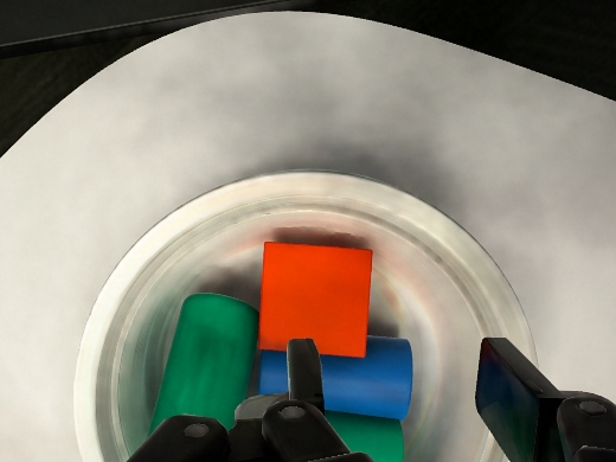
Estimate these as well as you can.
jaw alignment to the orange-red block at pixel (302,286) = Left by 22 mm and up by 3 mm.
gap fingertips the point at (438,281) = 62 mm.
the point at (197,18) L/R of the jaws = Left.
